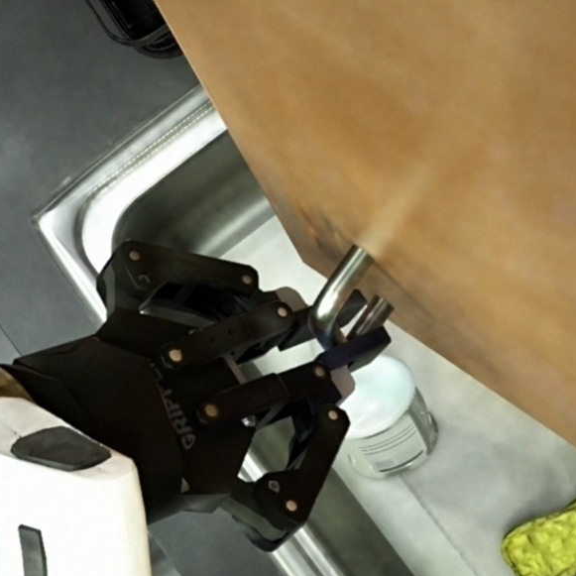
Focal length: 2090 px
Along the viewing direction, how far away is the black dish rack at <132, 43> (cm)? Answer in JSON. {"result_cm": 139}
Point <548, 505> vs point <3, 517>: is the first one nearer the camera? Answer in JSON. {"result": false}
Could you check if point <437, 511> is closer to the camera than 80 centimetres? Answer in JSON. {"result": false}
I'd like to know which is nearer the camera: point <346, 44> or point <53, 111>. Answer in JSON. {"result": "point <346, 44>"}
